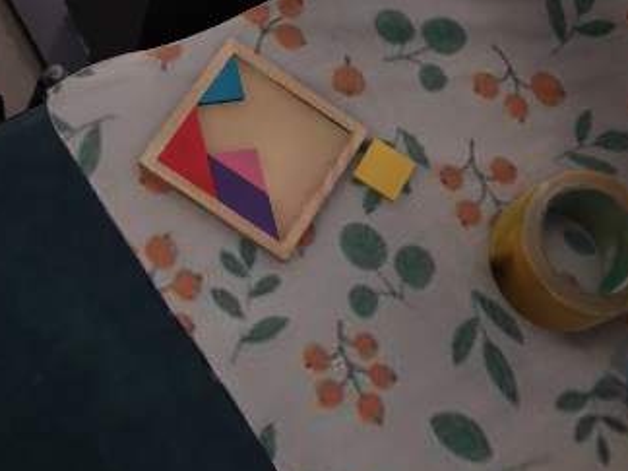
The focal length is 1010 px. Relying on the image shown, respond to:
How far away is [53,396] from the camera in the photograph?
61.4 cm

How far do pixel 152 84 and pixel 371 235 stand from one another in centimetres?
18.6

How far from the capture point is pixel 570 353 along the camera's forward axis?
727 mm

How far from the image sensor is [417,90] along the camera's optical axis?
0.759 metres

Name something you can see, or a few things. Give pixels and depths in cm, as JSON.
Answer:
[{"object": "colorful tangram puzzle board", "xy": [318, 140], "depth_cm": 71.9}]

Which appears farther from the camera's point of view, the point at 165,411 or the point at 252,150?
the point at 252,150

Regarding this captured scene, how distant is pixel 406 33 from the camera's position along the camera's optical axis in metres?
0.771

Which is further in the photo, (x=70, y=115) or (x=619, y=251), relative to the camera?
(x=619, y=251)

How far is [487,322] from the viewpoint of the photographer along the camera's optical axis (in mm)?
716

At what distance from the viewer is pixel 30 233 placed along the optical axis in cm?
64.1

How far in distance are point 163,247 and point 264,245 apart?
6.8 centimetres

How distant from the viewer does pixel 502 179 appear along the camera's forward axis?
0.756 m

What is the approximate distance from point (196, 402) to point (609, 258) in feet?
1.047

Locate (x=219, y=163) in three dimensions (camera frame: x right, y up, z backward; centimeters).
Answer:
(-6.5, 4.9, -68.6)

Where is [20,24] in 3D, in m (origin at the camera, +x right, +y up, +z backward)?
(-0.384, 0.276, -1.290)

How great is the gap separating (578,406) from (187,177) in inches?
12.32

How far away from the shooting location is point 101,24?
0.985 metres
